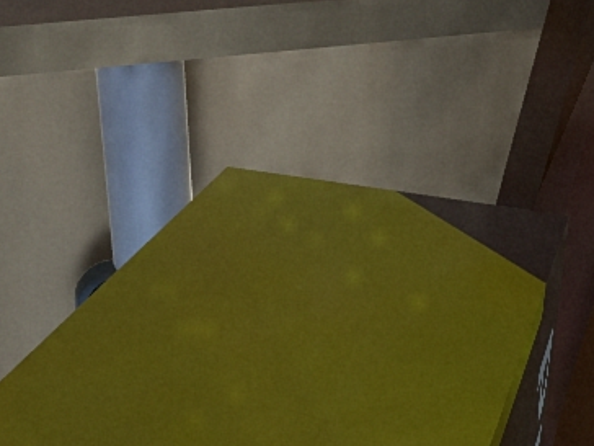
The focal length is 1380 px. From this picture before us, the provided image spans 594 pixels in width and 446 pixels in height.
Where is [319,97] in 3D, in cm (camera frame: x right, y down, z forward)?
(0.7, -4.0, 44.0)

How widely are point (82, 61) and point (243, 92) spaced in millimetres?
171

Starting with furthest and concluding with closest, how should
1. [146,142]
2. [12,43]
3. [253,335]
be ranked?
1. [146,142]
2. [12,43]
3. [253,335]

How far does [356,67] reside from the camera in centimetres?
43.9

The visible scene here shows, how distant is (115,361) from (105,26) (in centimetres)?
11.4

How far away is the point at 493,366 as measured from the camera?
0.164 meters

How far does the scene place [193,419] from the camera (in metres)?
0.149

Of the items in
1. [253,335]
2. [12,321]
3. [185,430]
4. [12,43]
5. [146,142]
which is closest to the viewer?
[185,430]

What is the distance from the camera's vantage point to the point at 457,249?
0.196 m

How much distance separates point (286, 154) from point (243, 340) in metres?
0.281

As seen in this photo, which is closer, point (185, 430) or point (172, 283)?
point (185, 430)

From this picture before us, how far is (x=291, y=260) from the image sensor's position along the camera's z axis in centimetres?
18.9

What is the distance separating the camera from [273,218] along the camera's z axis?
203 mm

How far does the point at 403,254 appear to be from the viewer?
19.3 centimetres

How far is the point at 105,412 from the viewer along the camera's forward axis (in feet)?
0.490

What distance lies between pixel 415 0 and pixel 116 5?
61 millimetres

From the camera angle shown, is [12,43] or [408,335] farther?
[12,43]

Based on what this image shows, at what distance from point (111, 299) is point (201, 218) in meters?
0.030

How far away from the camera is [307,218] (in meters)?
0.204

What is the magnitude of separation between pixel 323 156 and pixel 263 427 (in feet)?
1.003

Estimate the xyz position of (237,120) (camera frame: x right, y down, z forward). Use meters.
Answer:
(-0.019, -0.032, 0.433)

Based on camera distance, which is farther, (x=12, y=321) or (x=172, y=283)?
(x=12, y=321)

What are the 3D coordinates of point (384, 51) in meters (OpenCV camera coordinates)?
(0.028, -0.054, 0.440)
